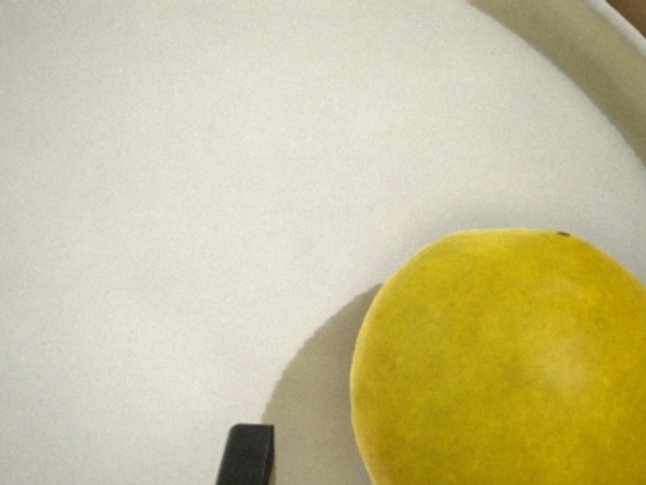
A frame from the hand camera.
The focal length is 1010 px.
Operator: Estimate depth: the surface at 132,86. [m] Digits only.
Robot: 0.233
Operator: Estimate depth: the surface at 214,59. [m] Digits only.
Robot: 0.231
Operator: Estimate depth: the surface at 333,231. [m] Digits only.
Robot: 0.238
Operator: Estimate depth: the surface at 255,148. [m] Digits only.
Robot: 0.235
